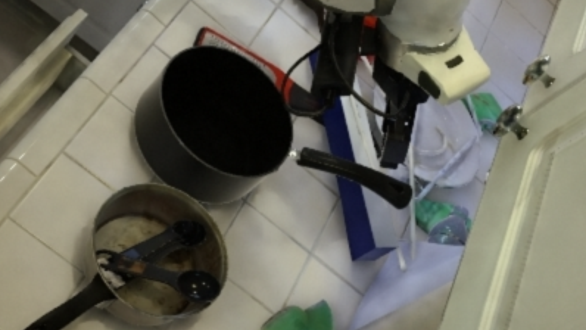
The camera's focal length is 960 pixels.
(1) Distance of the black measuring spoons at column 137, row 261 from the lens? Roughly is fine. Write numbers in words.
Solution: Forty-two inches
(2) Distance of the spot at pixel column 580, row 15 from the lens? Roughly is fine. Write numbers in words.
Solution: Thirty-three inches
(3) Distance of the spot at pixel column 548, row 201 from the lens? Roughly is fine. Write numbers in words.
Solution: Twenty-five inches
